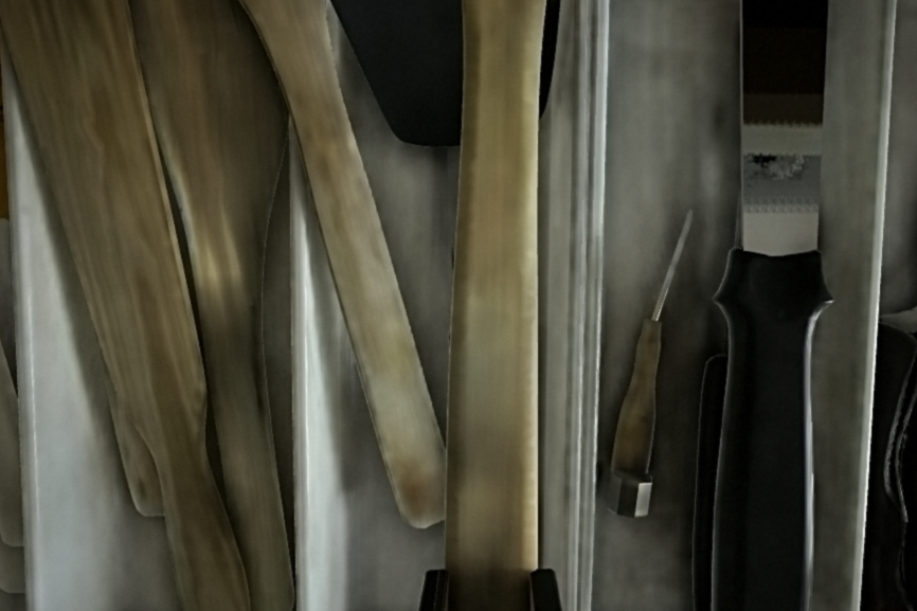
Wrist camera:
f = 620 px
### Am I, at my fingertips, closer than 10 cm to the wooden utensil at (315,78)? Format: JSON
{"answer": false}

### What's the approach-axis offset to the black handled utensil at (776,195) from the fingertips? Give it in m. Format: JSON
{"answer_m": 0.054}

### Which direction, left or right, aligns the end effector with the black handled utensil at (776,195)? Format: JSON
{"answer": "right"}

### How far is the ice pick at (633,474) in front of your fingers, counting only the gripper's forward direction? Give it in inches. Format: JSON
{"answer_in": 2.9}

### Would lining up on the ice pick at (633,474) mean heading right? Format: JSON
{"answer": true}

